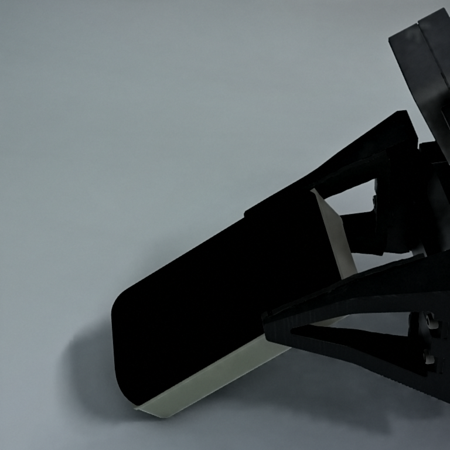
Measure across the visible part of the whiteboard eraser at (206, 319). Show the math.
True size: about 11.1 cm
Edge pixels: (116, 375), (345, 234)
Apparent size = sqrt((345 - 116)^2 + (375 - 234)^2) = 269 px
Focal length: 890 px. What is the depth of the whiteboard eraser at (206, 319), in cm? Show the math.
Depth = focal length * true size / apparent size = 890 * 11.1 / 269 = 36.7 cm
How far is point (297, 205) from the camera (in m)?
0.359
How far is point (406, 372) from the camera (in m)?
0.345
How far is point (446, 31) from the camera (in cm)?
30.9
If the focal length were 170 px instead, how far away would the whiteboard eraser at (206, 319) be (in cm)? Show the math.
Depth = focal length * true size / apparent size = 170 * 11.1 / 269 = 7.0 cm
